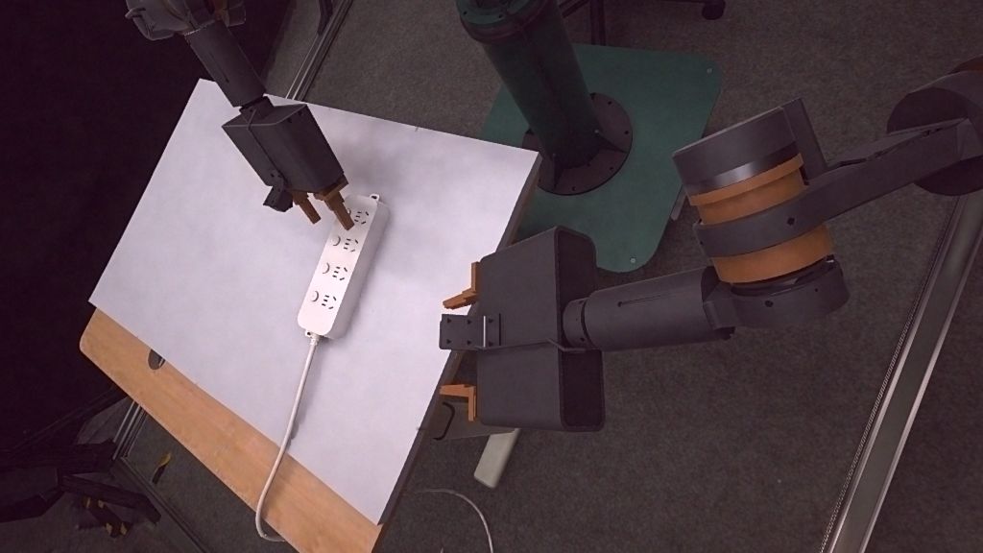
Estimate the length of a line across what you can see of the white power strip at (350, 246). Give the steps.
Real span ≈ 22.6 cm
Edges: (314, 345), (371, 193)
Span in pixels = √((371 - 314)² + (345 - 193)²) = 162 px
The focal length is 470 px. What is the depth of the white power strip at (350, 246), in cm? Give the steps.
Distance = focal length · real span / span in pixels = 470 · 22.6 / 162 = 65.6 cm
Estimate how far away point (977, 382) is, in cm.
87.6
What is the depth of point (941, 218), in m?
0.962
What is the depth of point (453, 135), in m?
0.668
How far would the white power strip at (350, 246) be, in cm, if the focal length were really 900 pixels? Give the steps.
Distance = focal length · real span / span in pixels = 900 · 22.6 / 162 = 125.6 cm
